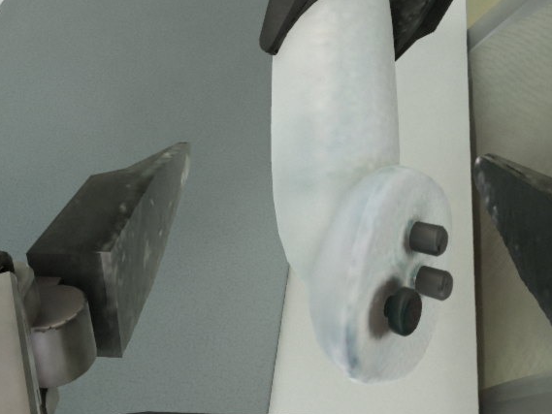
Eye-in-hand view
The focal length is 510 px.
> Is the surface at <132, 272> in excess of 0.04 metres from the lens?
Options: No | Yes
Yes
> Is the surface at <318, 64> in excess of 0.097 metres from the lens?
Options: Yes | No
Yes
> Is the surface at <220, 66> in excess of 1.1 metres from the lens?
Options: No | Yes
No
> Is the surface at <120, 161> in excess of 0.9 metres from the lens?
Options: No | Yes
No
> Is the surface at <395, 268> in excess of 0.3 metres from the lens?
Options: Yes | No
No
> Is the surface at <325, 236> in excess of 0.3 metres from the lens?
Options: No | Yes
No
